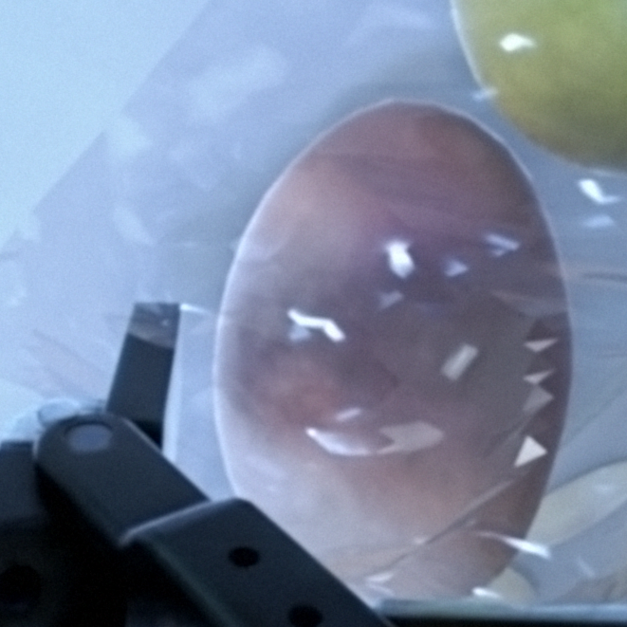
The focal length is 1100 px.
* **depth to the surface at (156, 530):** 9.7 cm
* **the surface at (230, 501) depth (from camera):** 10.1 cm
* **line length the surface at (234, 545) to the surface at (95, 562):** 2.8 cm
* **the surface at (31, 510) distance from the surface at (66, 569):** 0.8 cm
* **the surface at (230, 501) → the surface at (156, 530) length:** 0.8 cm
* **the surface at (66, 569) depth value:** 11.6 cm
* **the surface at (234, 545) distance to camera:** 9.5 cm
